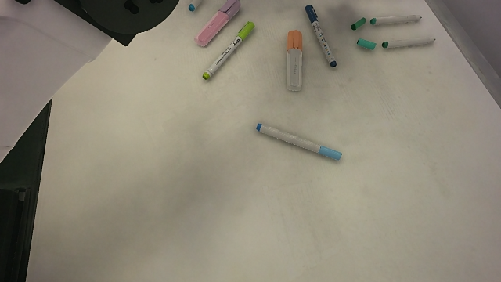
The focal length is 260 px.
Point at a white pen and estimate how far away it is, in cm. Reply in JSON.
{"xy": [307, 145], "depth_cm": 36.5}
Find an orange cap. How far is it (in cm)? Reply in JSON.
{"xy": [296, 40], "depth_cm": 43.9}
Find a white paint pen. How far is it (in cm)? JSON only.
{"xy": [403, 41], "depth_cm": 47.5}
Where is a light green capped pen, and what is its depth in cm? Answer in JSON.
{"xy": [228, 50], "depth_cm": 42.7}
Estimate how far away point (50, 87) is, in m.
0.16
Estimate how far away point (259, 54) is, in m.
0.45
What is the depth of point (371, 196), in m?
0.35
